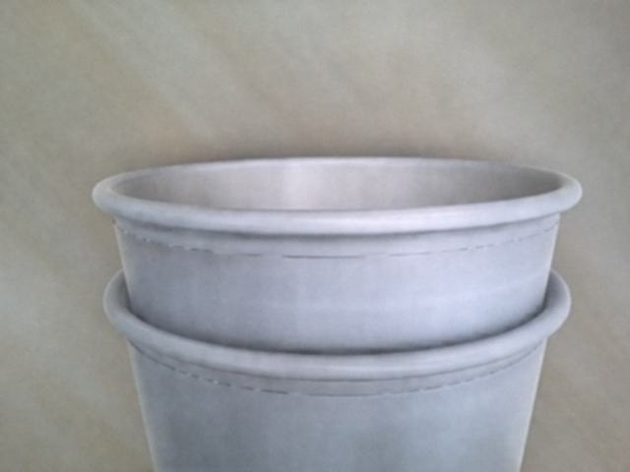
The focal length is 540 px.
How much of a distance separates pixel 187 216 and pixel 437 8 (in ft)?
0.365

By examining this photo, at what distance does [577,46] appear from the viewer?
0.148m

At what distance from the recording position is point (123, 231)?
0.281 feet

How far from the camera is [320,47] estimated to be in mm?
150

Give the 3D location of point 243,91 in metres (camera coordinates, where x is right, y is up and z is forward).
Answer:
(-0.020, 0.041, 0.152)

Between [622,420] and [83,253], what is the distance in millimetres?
164

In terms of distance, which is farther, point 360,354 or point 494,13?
point 494,13

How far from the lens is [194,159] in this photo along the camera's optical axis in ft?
0.505

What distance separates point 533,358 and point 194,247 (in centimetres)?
5.6

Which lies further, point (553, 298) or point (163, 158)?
point (163, 158)

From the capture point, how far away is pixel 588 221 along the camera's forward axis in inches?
5.99

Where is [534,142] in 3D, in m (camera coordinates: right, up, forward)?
(0.061, 0.026, 0.151)

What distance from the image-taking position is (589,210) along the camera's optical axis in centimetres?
15.2

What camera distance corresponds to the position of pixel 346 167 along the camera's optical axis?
148 millimetres

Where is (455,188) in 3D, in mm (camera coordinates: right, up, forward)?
(35, 12, 134)

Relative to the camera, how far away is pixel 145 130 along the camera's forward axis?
154 mm

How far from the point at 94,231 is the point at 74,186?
1.4cm

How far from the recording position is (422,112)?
151mm

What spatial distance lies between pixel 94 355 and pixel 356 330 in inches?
4.55

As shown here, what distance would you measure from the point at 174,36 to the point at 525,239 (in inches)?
4.56

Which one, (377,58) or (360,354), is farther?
(377,58)
